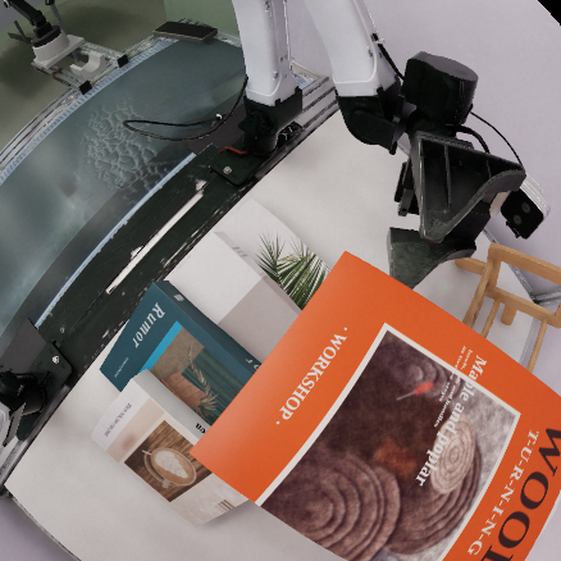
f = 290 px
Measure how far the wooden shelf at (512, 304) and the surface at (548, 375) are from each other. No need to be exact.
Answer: 8 inches.
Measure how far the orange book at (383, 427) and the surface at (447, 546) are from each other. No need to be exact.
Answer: 4 inches.
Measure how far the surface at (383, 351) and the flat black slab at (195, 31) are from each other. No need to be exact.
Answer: 34 inches.
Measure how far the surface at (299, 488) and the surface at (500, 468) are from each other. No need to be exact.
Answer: 6 inches.
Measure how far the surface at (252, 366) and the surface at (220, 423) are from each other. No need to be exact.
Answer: 7 inches.
